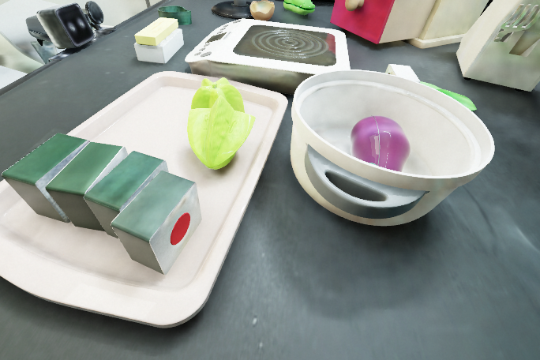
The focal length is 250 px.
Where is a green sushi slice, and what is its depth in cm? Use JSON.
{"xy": [90, 164], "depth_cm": 13.7}
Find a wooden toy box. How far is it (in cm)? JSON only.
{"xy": [395, 12], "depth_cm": 36.6}
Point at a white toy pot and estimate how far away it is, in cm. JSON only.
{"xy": [443, 164], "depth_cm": 17.6}
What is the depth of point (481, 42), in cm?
31.4
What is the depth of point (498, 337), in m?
0.124
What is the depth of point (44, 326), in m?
0.116
